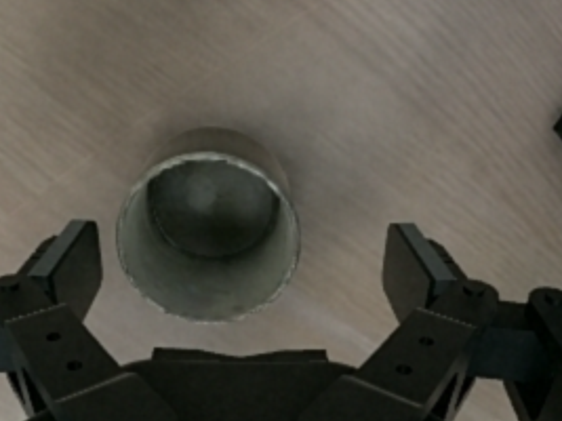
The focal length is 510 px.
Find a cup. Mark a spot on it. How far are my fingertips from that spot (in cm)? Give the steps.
Where the fingertips would meet: pixel (242, 244), depth ≈ 15.2 cm
Cup: pixel (226, 203), depth ≈ 18.8 cm
Forward = object depth - fingertip depth = 18.8 - 15.2 = 3.6 cm
Right of the fingertips ≈ -0.6 cm
Down from the fingertips ≈ -1.0 cm
Distance = sqrt(forward^2 + right^2 + down^2) = sqrt(3.6^2 + (-0.6)^2 + (-1.0)^2) = 3.8 cm
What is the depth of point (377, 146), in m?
0.189
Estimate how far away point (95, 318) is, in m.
0.207
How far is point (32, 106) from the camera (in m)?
0.182
